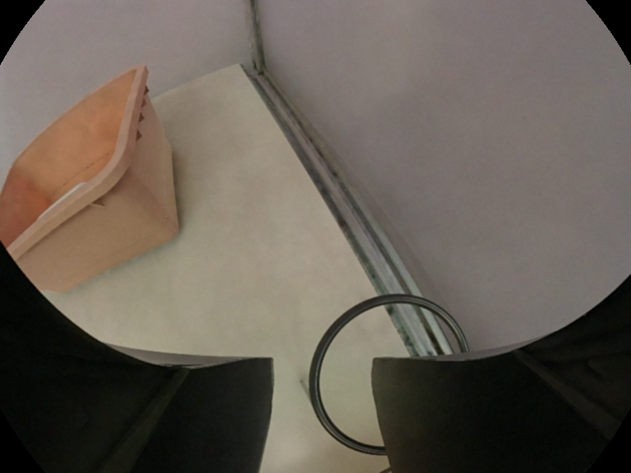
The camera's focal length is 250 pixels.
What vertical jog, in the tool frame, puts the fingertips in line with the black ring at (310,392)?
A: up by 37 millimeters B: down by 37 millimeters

B

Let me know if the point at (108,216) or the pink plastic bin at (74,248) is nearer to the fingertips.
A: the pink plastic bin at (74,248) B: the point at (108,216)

B

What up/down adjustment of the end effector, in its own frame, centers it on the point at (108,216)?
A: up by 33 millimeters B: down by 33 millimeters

A

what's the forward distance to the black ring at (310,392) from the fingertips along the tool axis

13 millimeters

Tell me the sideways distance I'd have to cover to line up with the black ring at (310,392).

Left by 5 millimeters

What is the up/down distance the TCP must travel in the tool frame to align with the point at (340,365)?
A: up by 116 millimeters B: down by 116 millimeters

B

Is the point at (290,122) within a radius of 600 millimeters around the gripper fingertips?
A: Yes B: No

A

